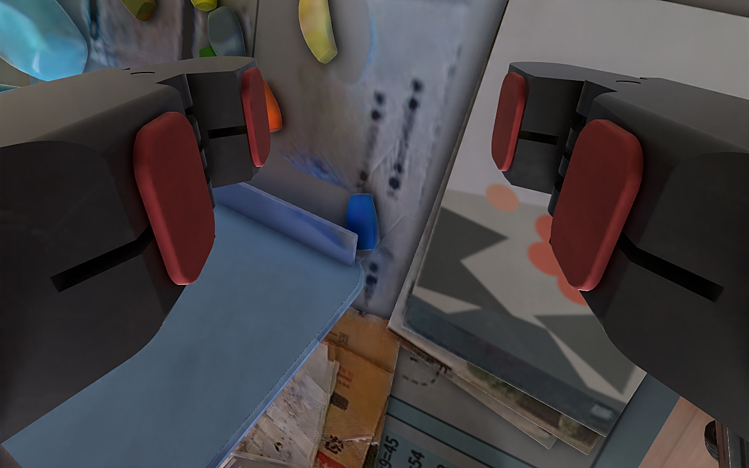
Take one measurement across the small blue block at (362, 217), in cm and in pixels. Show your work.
Physical span ≈ 4.5 cm
Edge pixels: (362, 193), (362, 249)
Span in pixels = 249 − 193 = 56 px
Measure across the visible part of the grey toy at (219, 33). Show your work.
Physical span ≈ 2.9 cm
Edge pixels: (208, 35), (241, 30)
Span in pixels = √((241 − 208)² + (35 − 30)²) = 33 px
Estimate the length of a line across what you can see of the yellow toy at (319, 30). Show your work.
Physical span ≈ 2.3 cm
Edge pixels: (302, 33), (332, 28)
Span in pixels = √((332 − 302)² + (33 − 28)²) = 30 px
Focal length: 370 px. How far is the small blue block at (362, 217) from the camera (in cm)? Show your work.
Distance from the camera = focal length × physical span ÷ span in pixels = 370 × 4.5 ÷ 56 = 29.7 cm
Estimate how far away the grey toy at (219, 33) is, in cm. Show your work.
Distance from the camera = focal length × physical span ÷ span in pixels = 370 × 2.9 ÷ 33 = 32.5 cm
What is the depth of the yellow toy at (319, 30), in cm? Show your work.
Distance from the camera = focal length × physical span ÷ span in pixels = 370 × 2.3 ÷ 30 = 28.4 cm
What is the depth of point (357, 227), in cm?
29.2
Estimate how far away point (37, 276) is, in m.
0.052
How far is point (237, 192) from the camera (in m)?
0.313
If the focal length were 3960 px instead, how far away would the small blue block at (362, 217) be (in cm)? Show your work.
Distance from the camera = focal length × physical span ÷ span in pixels = 3960 × 4.5 ÷ 56 = 318.2 cm
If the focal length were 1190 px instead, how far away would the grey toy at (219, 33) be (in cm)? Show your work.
Distance from the camera = focal length × physical span ÷ span in pixels = 1190 × 2.9 ÷ 33 = 104.6 cm
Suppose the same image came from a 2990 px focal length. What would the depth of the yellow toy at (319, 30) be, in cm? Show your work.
Distance from the camera = focal length × physical span ÷ span in pixels = 2990 × 2.3 ÷ 30 = 229.2 cm
